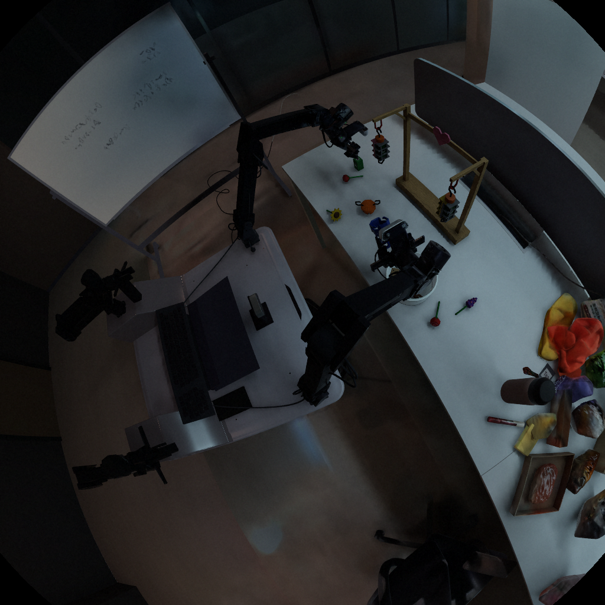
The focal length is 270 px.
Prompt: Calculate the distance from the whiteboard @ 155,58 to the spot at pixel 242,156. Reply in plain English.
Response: My estimate is 41.9 in.

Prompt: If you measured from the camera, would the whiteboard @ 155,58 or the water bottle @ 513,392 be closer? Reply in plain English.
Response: That's the water bottle.

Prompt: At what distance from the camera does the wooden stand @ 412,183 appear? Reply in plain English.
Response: Approximately 34.4 in.

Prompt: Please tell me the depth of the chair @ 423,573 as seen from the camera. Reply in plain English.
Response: 21.7 in from the camera.

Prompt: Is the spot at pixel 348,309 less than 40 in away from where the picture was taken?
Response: yes

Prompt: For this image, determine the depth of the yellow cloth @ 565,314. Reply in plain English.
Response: 23.3 in from the camera.

